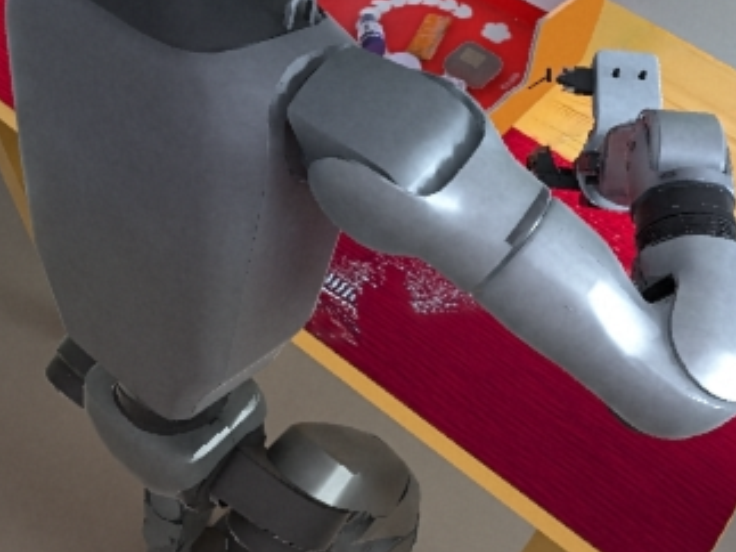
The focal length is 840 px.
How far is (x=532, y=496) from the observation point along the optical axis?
649mm

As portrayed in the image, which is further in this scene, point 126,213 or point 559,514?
point 559,514

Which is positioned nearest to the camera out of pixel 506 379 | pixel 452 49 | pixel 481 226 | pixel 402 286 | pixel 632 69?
pixel 481 226

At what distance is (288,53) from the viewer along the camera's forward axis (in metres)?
0.41

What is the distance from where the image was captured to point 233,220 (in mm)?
440

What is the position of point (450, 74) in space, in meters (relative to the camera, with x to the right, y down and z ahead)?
(0.088, -0.215, 0.901)

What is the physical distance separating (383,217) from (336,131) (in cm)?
4.6

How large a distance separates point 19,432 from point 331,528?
918 millimetres

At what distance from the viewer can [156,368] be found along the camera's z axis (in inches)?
21.61

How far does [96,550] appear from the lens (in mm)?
1333

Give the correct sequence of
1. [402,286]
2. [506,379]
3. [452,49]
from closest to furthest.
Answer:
1. [506,379]
2. [402,286]
3. [452,49]

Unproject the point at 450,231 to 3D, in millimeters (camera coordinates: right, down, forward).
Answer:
(39, -21, 397)

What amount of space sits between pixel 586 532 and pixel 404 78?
1.298ft

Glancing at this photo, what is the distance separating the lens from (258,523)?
69.3 centimetres

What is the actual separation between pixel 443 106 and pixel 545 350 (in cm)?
13.1

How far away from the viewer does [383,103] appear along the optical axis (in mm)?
405

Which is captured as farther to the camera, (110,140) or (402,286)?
(402,286)

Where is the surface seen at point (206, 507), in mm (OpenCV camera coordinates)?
(-139, 200, 726)

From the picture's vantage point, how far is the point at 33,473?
140.0cm

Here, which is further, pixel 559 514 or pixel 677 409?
pixel 559 514

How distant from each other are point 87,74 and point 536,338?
0.27 meters

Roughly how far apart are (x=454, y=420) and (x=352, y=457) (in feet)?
0.35

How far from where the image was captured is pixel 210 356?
0.51m
